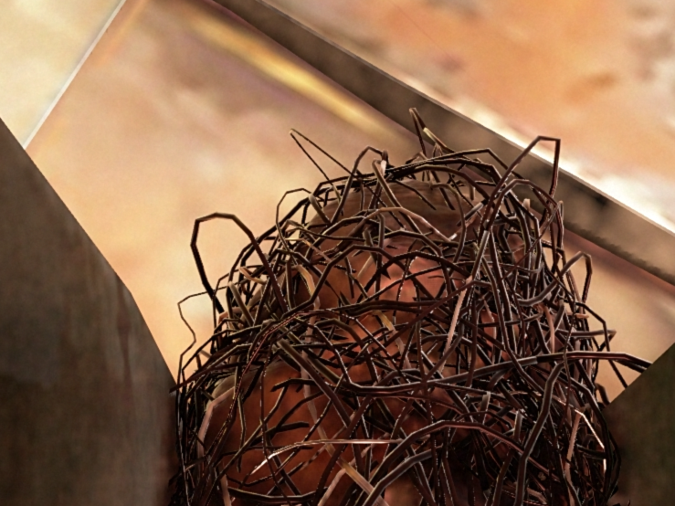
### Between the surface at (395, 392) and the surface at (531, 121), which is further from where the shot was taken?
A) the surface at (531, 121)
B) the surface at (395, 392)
A

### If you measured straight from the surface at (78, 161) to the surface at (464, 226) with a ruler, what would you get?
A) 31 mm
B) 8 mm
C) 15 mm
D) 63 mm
D

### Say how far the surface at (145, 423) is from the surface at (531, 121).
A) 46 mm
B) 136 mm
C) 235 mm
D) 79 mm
D

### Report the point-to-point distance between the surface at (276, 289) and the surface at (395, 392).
16 mm

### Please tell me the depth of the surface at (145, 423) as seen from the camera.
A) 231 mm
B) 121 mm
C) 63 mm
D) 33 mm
C

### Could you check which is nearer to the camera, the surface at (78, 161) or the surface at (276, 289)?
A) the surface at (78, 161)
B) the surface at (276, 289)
B

